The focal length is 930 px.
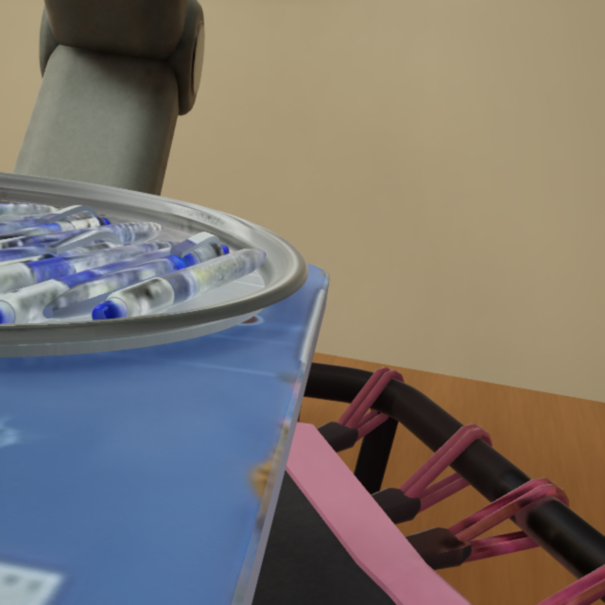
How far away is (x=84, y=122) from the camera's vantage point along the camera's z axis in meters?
1.11

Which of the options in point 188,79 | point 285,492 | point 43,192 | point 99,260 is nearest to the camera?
point 99,260

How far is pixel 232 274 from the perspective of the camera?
32.1cm

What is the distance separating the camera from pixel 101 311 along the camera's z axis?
245 millimetres

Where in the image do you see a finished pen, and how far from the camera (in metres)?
(175, 293), 0.278 metres

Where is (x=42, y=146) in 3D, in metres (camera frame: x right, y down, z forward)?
(-0.304, -0.183, 1.085)

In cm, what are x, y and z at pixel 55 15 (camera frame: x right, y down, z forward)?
(-29.9, -34.7, 112.2)

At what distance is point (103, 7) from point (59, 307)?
0.93 metres

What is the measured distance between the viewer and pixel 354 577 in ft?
1.72

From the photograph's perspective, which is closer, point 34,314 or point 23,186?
point 34,314

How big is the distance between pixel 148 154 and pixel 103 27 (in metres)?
0.17

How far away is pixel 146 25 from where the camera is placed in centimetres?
111.2

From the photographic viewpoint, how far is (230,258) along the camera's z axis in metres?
0.33

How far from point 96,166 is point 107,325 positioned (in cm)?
87.9

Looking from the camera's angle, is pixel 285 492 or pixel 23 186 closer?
pixel 23 186

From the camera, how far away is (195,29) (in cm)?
119.5

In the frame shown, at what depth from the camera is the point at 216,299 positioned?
0.31m

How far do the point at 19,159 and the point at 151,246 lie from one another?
0.82m
